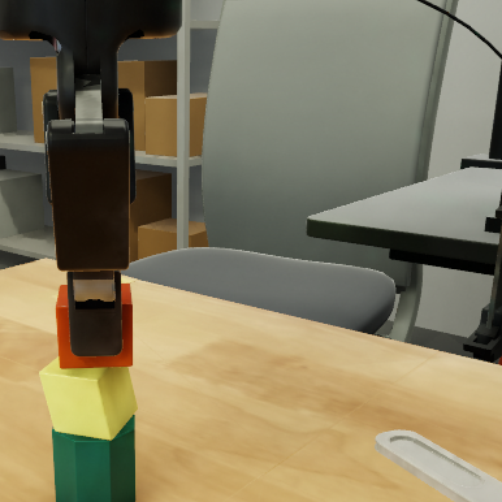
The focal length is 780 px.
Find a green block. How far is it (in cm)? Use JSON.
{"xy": [96, 490], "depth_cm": 34.8}
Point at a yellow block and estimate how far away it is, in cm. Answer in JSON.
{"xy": [72, 412], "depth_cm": 34.1}
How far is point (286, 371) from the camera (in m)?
0.509
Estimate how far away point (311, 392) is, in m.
0.478
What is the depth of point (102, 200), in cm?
27.0
